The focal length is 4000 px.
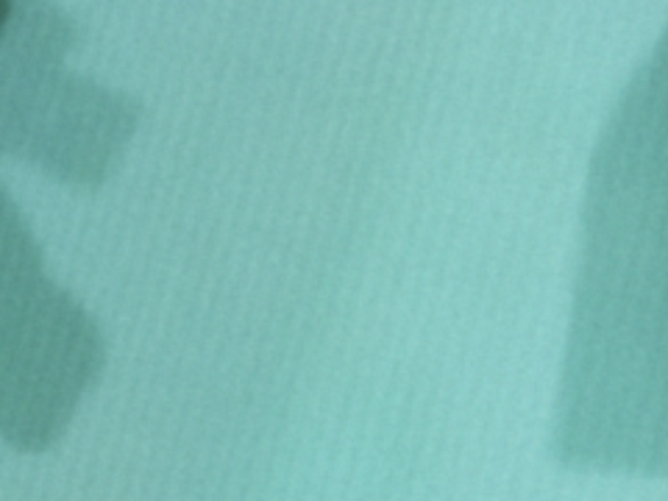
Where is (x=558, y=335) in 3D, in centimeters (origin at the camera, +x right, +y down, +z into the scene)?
(3.0, 1.1, 53.2)

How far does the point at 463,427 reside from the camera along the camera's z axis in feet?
1.750

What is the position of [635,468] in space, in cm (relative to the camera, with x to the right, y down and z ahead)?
(3.9, 2.8, 51.8)

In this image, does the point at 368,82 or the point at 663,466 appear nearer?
the point at 663,466

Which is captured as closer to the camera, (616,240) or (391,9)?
(616,240)

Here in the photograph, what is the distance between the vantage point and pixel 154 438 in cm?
55.8

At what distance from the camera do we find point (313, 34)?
1.878ft

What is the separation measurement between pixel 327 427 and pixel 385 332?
15 mm

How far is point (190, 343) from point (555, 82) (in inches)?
2.50

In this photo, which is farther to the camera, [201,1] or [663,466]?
[201,1]

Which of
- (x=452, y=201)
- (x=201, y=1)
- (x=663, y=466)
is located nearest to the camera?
(x=663, y=466)

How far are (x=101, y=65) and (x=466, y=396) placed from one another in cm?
8.9

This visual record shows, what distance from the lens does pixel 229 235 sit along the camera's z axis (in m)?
0.566

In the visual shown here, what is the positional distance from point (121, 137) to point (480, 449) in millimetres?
84

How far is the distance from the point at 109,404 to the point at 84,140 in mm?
44

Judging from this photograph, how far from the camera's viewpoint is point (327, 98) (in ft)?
1.859

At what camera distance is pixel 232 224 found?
566 mm

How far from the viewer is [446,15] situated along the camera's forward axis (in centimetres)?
56.2

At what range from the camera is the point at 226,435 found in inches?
21.73

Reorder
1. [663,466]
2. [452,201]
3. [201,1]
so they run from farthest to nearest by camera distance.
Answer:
[201,1] → [452,201] → [663,466]

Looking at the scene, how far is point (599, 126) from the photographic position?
0.542 meters

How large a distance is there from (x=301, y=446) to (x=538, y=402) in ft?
0.118

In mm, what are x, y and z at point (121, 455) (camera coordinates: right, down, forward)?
(-30, 29, 560)
